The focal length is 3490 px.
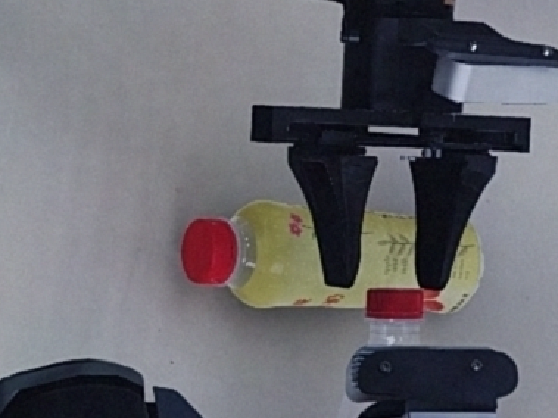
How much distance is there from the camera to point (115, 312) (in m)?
2.055

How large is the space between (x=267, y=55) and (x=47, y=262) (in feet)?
0.813

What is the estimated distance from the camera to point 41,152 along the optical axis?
6.841 feet

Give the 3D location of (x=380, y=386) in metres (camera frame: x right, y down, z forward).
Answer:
(0.050, 0.086, 1.705)

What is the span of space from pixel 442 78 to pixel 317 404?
1.325ft

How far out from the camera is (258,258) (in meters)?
2.062

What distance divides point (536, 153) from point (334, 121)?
1.750 ft

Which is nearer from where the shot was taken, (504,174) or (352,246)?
(352,246)

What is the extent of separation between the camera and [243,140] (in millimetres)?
2171

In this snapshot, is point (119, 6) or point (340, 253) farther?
point (119, 6)

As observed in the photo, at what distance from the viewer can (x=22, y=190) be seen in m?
2.064

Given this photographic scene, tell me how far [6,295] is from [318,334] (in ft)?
0.695

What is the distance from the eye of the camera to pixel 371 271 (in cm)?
209.8

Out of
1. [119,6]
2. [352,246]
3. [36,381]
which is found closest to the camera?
[36,381]

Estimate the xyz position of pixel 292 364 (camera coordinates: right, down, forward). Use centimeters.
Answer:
(0.8, 9.3, 210.4)

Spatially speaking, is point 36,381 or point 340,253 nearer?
point 36,381

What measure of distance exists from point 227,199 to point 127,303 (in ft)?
0.379

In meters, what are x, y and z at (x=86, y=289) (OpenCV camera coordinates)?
(-0.113, 0.047, 2.052)

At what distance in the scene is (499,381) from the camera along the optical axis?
1718mm

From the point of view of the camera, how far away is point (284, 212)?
2076 mm

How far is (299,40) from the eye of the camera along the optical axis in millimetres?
2236

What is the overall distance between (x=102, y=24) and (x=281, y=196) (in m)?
0.154

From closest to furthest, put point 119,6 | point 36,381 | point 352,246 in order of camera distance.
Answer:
point 36,381 < point 352,246 < point 119,6
